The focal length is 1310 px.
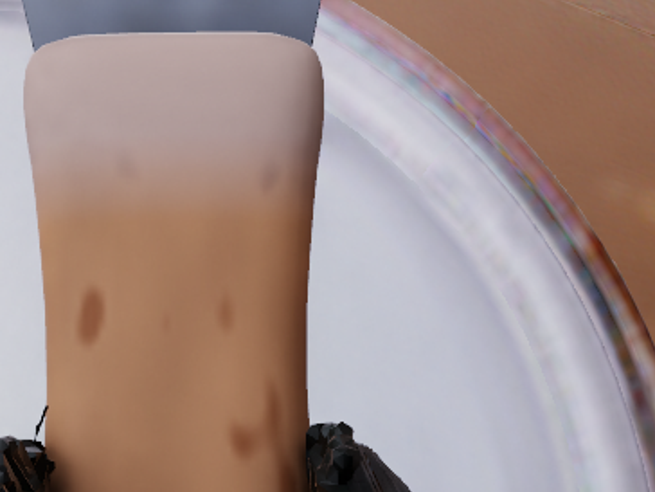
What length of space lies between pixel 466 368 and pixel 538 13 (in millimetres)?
260

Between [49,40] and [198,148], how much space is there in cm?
1.8

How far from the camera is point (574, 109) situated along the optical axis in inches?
15.92

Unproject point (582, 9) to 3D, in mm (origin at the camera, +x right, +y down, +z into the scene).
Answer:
(79, -74, 415)

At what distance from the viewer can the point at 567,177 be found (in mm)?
397

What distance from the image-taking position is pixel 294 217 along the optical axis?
0.332 ft

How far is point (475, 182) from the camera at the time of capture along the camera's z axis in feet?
0.582

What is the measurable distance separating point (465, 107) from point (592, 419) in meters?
0.045

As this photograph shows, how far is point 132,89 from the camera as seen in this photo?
102 millimetres

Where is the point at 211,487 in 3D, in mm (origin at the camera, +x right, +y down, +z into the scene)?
(-8, 17, 94)

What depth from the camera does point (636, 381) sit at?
6.96 inches

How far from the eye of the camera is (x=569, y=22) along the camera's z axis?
413mm

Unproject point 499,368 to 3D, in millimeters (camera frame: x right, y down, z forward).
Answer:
(22, 16, 174)

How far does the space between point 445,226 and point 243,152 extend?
8.1 cm

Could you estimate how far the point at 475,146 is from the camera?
0.185 metres

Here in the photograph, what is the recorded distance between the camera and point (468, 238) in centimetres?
17.9
